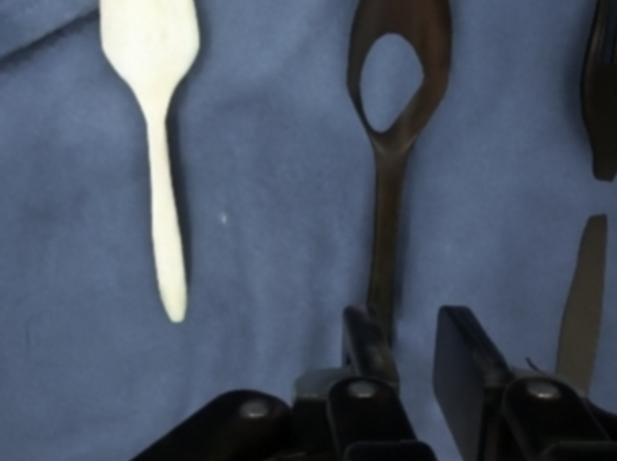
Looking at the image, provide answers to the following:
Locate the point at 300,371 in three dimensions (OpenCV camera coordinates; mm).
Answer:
(-3, 56, 298)

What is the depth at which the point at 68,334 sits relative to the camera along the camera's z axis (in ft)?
0.99

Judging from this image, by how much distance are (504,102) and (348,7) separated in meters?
0.06

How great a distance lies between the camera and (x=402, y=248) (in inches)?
11.00

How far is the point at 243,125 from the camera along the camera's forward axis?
267mm

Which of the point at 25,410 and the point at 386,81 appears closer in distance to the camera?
the point at 386,81

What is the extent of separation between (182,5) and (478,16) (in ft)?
0.31

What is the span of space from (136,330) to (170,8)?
0.13 meters

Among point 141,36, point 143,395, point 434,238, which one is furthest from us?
point 143,395

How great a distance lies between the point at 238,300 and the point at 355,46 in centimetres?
10.4

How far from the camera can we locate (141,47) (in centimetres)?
25.0

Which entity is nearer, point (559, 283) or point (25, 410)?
point (559, 283)

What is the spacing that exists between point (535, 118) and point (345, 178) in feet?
0.21

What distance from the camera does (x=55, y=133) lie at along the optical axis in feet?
0.91

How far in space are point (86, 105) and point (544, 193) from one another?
0.17 meters

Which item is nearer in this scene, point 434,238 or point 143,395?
point 434,238

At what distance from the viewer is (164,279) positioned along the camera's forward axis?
0.28m

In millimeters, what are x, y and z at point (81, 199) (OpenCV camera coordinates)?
(-86, -12, 283)

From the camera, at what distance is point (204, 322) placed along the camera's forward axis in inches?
11.56

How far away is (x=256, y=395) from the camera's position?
122mm

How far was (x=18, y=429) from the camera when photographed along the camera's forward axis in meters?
0.32

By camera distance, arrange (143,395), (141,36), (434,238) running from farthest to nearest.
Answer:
(143,395) > (434,238) > (141,36)

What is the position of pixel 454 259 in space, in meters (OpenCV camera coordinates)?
(0.052, 0.011, 0.277)
